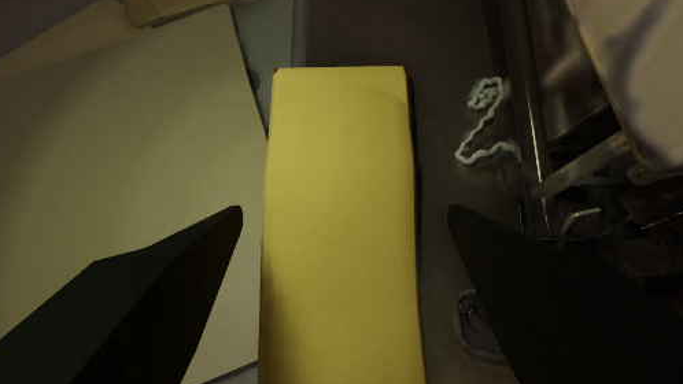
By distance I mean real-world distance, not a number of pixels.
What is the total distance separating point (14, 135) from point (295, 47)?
21.5cm

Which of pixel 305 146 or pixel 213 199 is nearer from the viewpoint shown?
pixel 305 146

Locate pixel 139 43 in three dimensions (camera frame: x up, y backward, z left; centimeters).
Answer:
(10.9, -21.1, 14.8)

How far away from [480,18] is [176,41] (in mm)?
205

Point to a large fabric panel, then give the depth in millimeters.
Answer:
(106, 15), 221 millimeters

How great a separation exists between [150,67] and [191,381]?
0.669 ft

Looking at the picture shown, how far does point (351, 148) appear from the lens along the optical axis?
0.086 metres

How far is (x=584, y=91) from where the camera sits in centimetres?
6.8

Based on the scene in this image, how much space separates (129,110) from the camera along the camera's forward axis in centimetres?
19.7

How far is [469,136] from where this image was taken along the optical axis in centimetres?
9.7

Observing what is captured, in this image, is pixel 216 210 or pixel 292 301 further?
pixel 216 210

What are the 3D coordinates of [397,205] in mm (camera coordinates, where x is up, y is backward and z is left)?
(-4, -84, -16)

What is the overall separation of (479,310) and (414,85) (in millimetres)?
76

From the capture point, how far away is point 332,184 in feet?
0.273

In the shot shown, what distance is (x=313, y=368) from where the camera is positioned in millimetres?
77

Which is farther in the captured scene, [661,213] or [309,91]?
[309,91]

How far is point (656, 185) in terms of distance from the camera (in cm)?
6.3

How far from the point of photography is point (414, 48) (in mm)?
109

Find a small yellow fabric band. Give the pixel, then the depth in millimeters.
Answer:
(360,198), 83 millimeters
